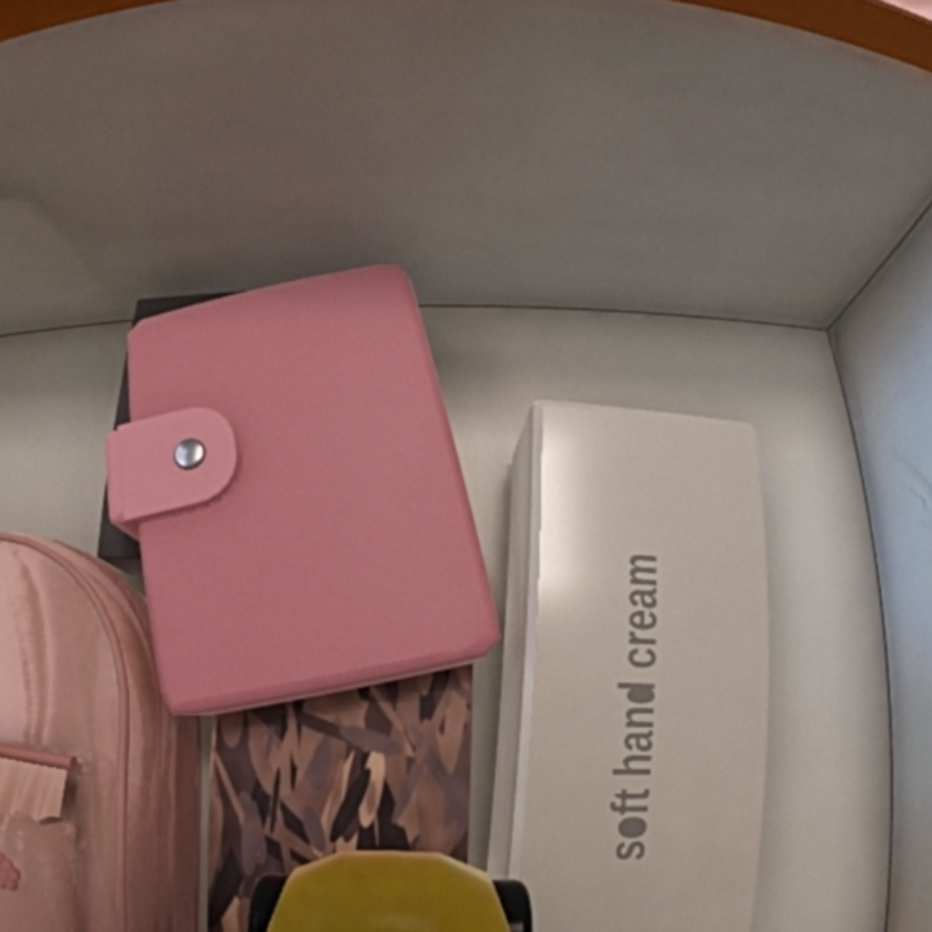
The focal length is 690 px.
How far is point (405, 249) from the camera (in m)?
0.17
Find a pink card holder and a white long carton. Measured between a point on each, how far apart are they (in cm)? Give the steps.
Pink card holder: at (282, 562), depth ≈ 13.2 cm
White long carton: at (657, 860), depth ≈ 11.9 cm
Difference in the image plane ≈ 9.5 cm
Depth difference = 13.2 - 11.9 = 1.3 cm
Distance = sqrt(difference in the image plane^2 + depth difference^2) = sqrt(9.5^2 + 1.3^2) = 9.6 cm
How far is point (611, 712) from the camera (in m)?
0.13
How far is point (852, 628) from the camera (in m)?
0.16
